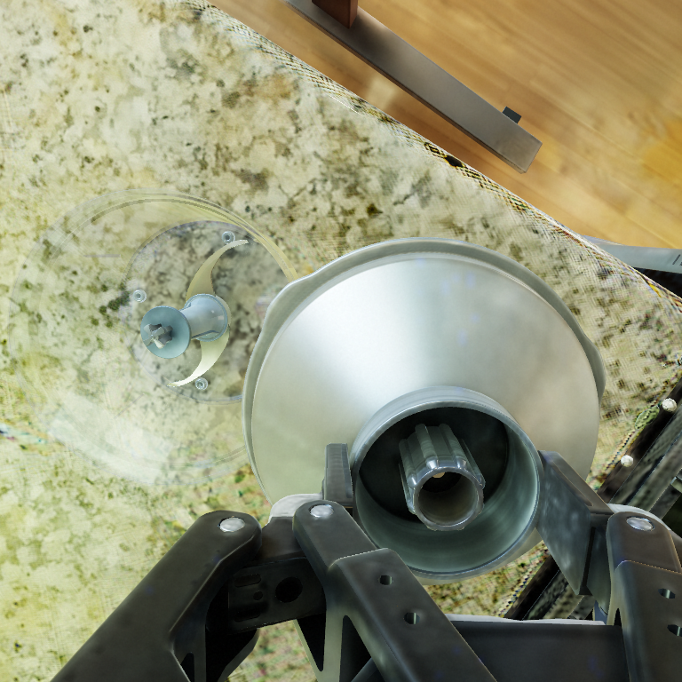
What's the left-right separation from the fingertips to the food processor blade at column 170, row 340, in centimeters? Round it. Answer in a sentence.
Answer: Centering the tool tip on the food processor blade at column 170, row 340 calls for a sideways translation of 12 centimeters to the left.
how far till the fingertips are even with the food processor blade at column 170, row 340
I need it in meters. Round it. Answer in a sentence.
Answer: The gripper's remaining advance to be level with the food processor blade at column 170, row 340 is 0.11 meters.
